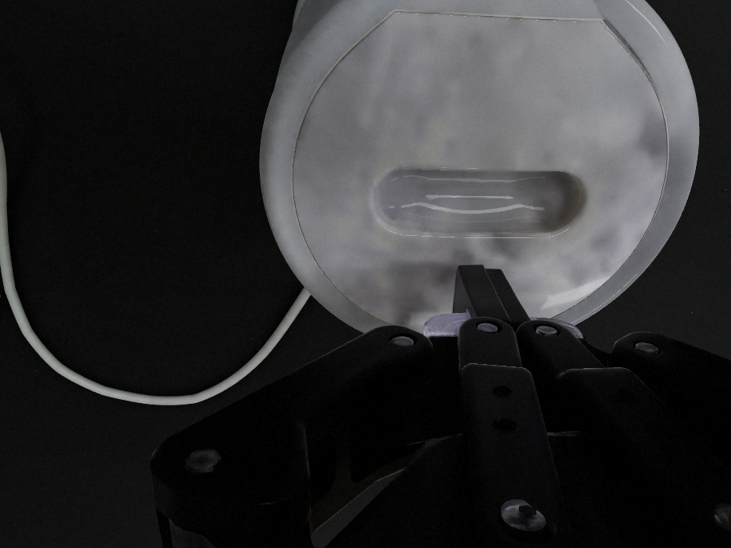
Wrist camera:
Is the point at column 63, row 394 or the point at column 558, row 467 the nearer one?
The point at column 558, row 467
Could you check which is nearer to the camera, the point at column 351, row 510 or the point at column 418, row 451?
The point at column 418, row 451
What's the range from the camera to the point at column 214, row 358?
17.1 inches
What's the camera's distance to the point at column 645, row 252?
7.2 inches
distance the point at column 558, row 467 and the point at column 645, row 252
4.4 inches
